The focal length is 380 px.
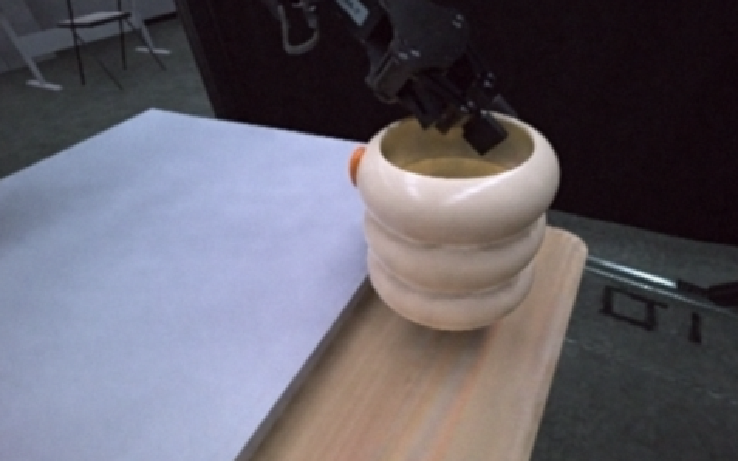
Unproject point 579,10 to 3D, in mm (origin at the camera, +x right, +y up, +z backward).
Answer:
(483, 506, -880)

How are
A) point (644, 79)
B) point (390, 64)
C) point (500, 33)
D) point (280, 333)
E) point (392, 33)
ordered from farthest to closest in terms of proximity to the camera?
point (500, 33) → point (644, 79) → point (280, 333) → point (392, 33) → point (390, 64)

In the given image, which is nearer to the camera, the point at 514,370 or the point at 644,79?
the point at 514,370

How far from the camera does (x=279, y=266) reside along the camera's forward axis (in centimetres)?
30.9

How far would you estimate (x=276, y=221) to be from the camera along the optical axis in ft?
1.171

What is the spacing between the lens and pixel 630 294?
1.019 meters

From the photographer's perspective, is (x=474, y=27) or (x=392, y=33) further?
(x=474, y=27)

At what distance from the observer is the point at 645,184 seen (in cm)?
97.3

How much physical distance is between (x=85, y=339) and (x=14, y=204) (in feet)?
0.891

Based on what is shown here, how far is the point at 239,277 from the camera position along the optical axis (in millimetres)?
303

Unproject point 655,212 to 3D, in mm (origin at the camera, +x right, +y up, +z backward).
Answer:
(752, 46, -1002)

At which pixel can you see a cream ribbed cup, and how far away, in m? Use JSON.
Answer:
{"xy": [472, 259], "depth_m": 0.180}

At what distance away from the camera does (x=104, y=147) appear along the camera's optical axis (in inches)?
20.46

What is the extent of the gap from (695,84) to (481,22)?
0.495m

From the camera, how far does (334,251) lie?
0.319 metres

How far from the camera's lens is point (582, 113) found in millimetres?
957

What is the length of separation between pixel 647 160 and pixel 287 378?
1.052m

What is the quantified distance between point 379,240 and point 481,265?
5.3 centimetres
